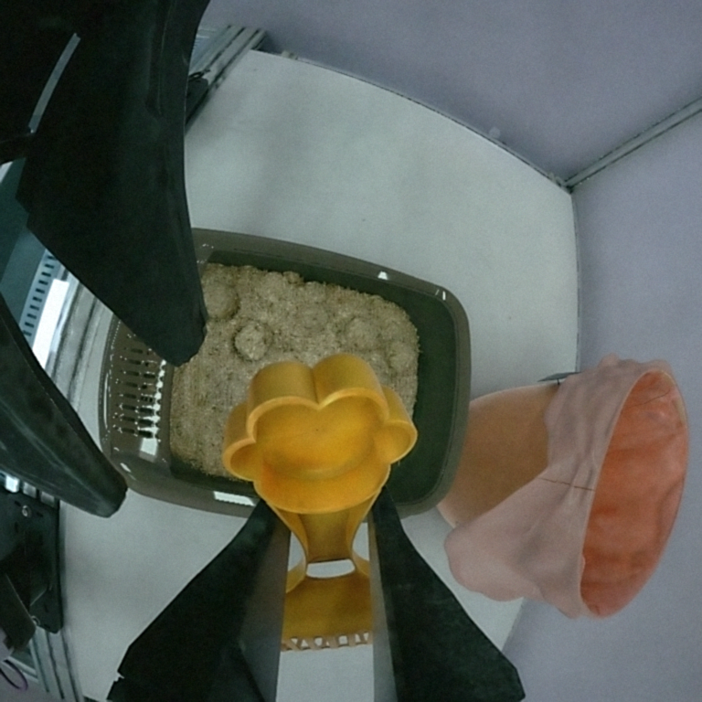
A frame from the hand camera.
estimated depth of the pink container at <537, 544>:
19 centimetres
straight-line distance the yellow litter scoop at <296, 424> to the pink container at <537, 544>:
22 centimetres
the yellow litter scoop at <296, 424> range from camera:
8 centimetres
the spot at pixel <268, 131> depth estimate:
40 centimetres
